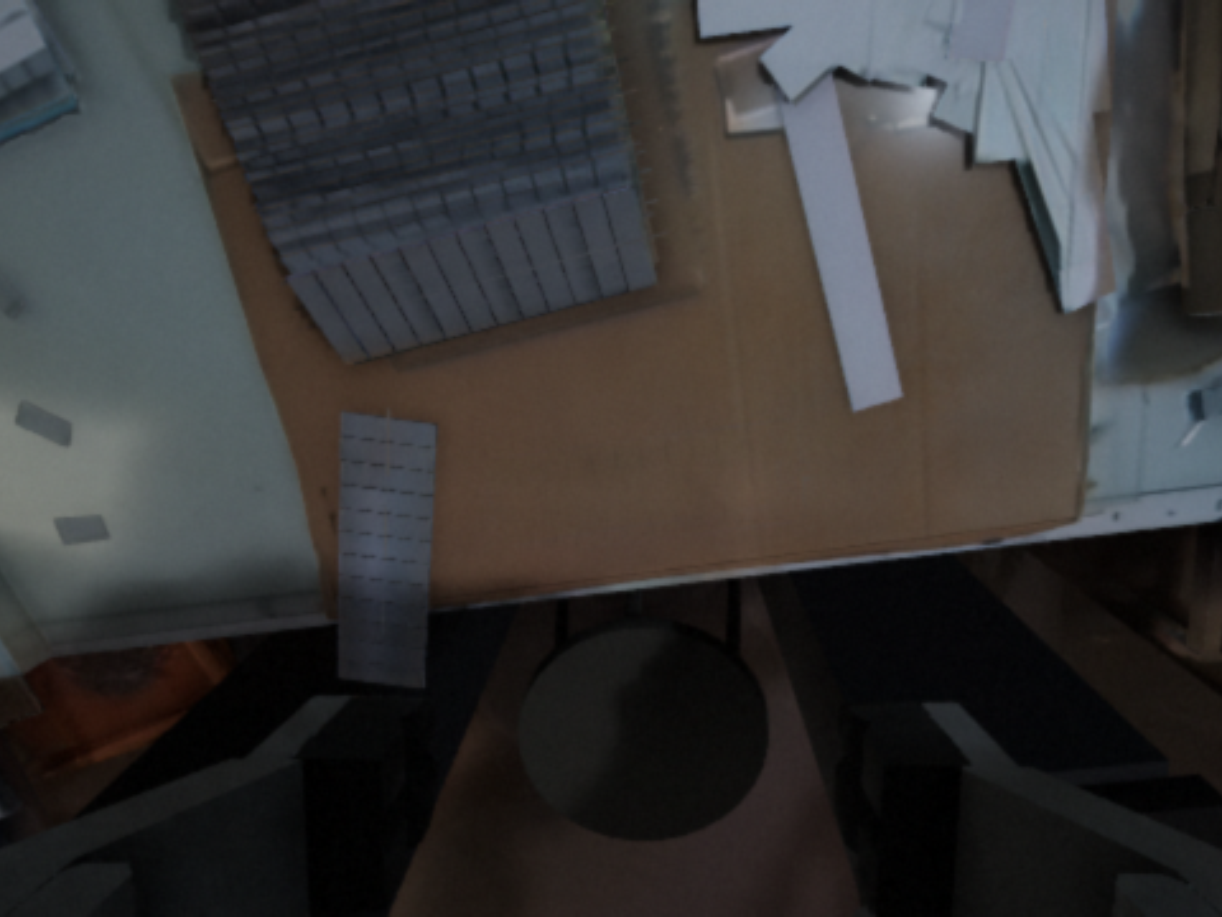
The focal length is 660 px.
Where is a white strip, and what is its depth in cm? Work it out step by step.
Pixel: (818, 169)
Endpoints: (806, 97), (877, 404)
Span in the image = √((877 - 806)² + (404 - 97)²) = 315 px
Actual span ≈ 11.9 cm
Depth = focal length · actual span / span in the image = 660 · 11.9 / 315 = 24.9 cm
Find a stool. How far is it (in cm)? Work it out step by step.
Pixel: (658, 760)
Endpoints: (517, 729), (765, 700)
Span in the image = √((765 - 517)² + (729 - 700)²) = 250 px
Actual span ≈ 27.3 cm
Depth = focal length · actual span / span in the image = 660 · 27.3 / 250 = 72.1 cm
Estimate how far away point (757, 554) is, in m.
0.290
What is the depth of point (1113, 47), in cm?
23.7
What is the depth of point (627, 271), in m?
0.250
